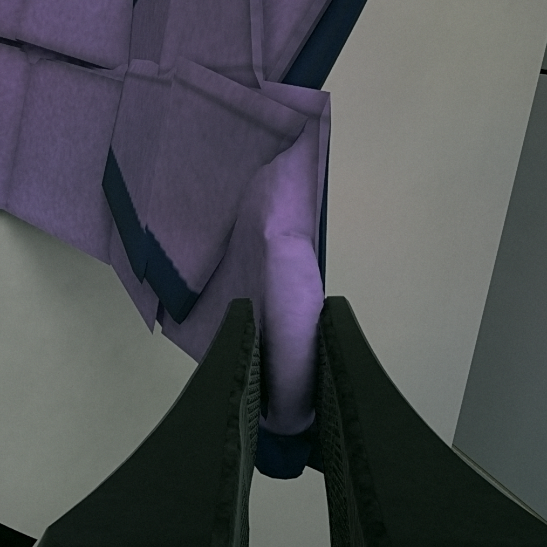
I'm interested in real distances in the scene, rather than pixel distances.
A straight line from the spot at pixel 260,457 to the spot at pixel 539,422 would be 56.5 centimeters long.
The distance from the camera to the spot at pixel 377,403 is 9.9 centimeters.
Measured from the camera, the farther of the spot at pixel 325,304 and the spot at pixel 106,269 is the spot at pixel 106,269.
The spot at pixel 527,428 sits 63.6 centimeters from the camera.
